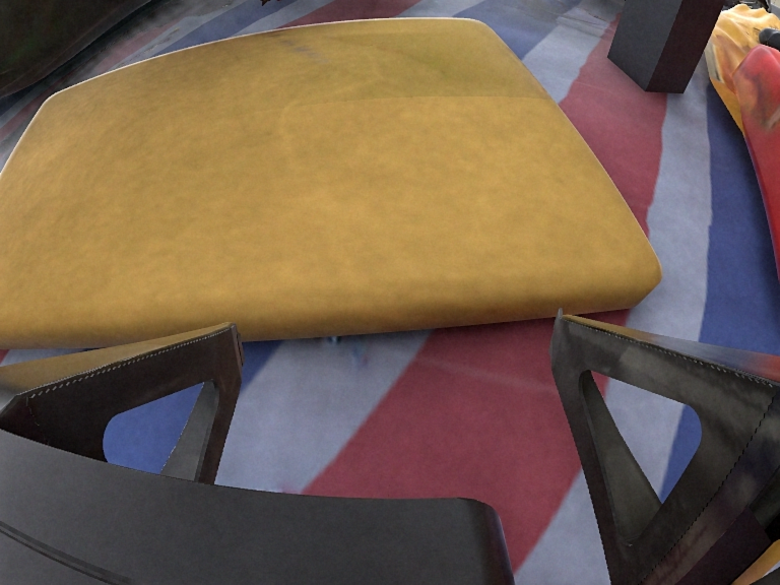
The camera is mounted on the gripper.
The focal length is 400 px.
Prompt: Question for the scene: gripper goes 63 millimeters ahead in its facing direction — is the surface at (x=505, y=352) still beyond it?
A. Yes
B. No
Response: B

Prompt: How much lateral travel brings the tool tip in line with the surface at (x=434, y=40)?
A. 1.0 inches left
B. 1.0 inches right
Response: B

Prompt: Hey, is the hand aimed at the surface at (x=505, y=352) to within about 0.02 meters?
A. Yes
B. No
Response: B

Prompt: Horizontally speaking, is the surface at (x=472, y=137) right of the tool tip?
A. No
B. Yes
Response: B

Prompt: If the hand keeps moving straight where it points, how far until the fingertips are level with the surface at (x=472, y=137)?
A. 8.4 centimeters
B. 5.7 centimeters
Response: A

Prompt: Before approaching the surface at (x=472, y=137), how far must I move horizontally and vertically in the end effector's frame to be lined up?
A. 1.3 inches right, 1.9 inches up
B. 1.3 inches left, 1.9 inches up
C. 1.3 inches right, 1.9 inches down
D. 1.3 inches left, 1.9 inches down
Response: A

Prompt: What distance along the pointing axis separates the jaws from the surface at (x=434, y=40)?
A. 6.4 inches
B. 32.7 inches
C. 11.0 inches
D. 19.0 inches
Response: A

